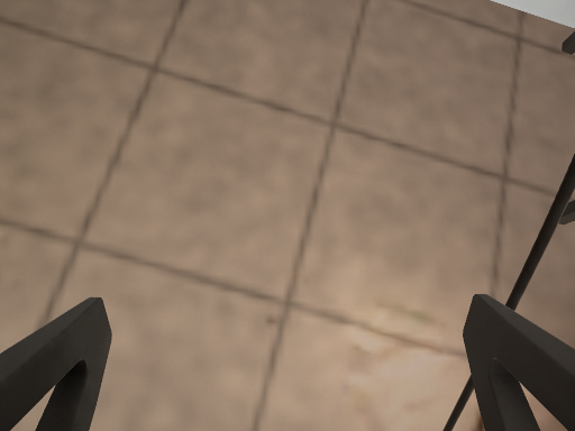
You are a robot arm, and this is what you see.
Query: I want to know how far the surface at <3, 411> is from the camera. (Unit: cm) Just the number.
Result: 7.6
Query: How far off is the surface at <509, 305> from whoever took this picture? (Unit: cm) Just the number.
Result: 34.5
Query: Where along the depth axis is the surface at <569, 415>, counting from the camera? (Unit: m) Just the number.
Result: 0.074
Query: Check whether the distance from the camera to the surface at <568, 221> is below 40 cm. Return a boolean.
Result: false
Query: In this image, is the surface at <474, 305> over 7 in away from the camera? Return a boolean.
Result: false
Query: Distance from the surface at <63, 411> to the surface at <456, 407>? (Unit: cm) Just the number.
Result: 43.6
